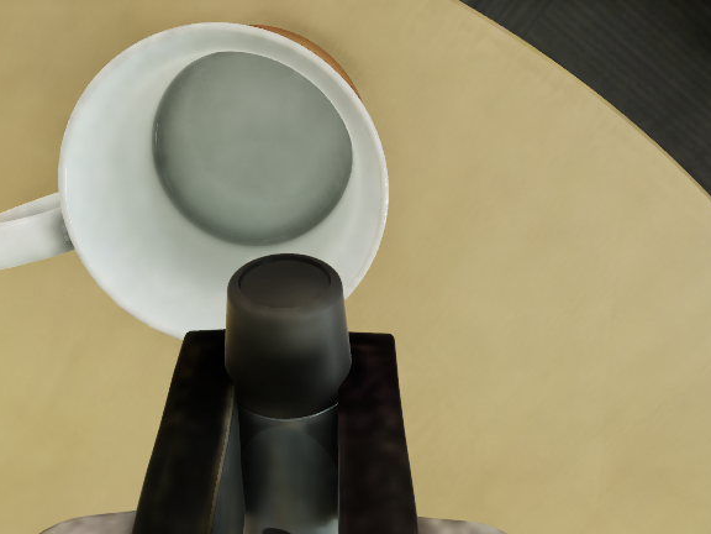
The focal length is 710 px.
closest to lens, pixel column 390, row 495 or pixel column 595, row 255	pixel column 390, row 495
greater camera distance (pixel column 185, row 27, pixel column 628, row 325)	pixel column 628, row 325
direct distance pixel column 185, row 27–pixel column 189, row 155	0.100 m
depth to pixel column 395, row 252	0.301 m
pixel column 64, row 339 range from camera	0.308 m
